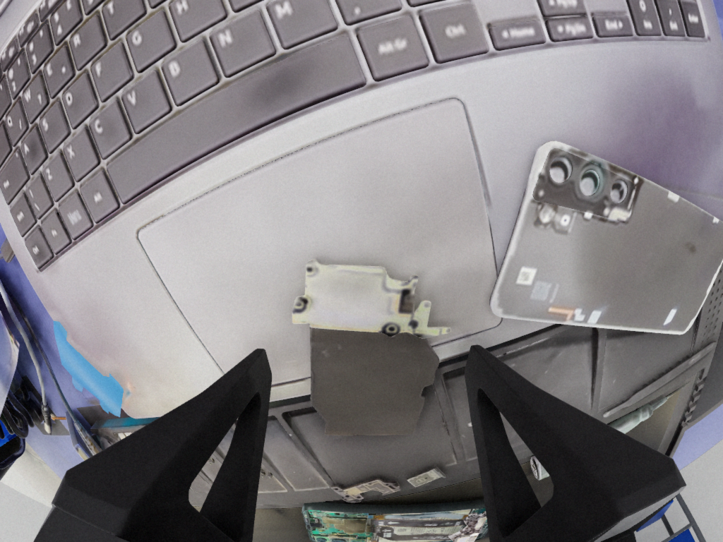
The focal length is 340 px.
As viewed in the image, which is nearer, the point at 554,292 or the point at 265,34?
the point at 265,34

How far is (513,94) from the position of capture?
8.4 centimetres

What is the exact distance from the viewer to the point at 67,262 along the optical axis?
0.364 feet

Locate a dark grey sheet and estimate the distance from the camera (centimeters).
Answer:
[358,349], 12.6 centimeters

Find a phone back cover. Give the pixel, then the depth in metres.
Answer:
(643, 276), 0.109 metres

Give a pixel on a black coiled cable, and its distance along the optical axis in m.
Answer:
(16, 420), 0.173 m

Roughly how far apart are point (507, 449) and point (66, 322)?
205mm

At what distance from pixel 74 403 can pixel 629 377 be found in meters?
0.383

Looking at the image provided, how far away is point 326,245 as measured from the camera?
10.8cm

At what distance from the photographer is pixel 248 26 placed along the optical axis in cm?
7.5

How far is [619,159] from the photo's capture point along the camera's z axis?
91mm

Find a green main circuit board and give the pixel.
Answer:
(333, 532)

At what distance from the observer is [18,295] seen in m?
0.147

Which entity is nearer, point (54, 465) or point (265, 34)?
point (265, 34)

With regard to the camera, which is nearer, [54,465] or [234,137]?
[234,137]

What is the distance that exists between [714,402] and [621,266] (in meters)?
0.245

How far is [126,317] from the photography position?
123 millimetres

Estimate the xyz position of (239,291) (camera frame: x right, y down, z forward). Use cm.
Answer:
(-4.4, 0.7, 11.6)

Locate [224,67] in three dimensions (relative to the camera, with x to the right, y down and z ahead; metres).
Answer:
(-0.041, -0.060, 0.081)

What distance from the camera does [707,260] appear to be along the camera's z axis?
104 mm

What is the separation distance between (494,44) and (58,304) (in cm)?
21.6
